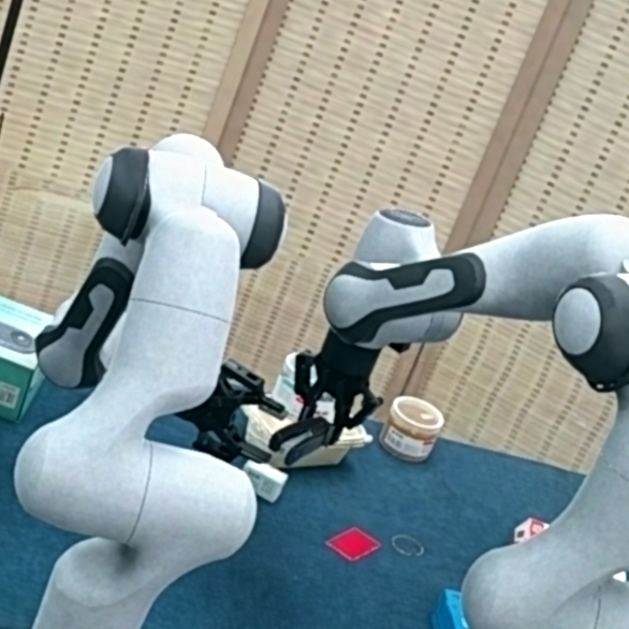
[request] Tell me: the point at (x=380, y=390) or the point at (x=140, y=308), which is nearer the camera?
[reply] the point at (x=140, y=308)
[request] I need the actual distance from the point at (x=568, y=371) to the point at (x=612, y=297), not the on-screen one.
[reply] 139 centimeters
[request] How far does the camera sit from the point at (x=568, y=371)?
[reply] 310 centimeters
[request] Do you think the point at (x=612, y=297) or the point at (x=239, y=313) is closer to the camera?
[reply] the point at (x=612, y=297)
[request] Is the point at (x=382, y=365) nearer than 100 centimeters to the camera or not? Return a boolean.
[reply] false
